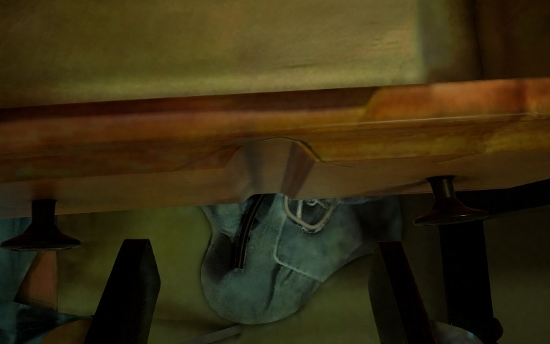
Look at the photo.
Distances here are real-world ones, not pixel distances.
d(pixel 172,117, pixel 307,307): 29 inches
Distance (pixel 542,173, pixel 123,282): 8 inches
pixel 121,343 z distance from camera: 4 inches
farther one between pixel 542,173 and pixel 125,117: Pixel 542,173
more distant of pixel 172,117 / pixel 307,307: Pixel 307,307
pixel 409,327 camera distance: 4 inches
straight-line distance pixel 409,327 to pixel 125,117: 4 inches
